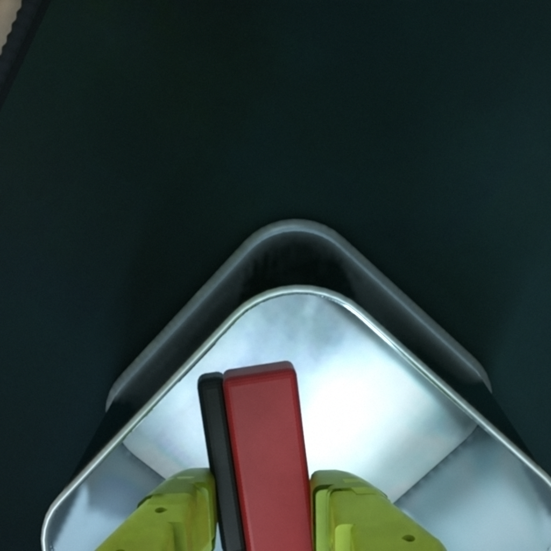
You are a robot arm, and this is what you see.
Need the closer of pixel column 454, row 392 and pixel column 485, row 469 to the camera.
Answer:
Closer: pixel column 454, row 392
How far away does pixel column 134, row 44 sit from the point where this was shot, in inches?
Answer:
About 4.7 in.
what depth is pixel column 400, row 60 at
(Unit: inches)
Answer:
The camera is 4.7 in from pixel column 400, row 60.
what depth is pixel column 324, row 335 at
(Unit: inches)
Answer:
5.1 in or so.
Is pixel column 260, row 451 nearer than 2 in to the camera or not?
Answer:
no
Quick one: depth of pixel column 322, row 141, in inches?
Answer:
It's roughly 4.8 in from the lens.
